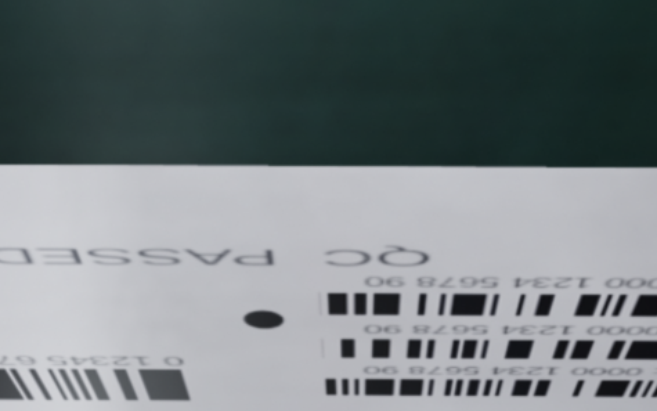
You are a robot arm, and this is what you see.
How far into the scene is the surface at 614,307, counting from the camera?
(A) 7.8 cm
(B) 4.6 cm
A
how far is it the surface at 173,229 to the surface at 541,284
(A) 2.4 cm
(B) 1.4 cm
A
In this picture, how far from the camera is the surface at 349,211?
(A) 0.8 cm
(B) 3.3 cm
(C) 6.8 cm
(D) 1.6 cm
C
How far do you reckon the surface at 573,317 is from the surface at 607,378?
1.1 cm
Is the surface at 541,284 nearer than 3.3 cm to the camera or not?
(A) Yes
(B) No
B
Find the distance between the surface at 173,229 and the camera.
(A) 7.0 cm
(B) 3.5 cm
A
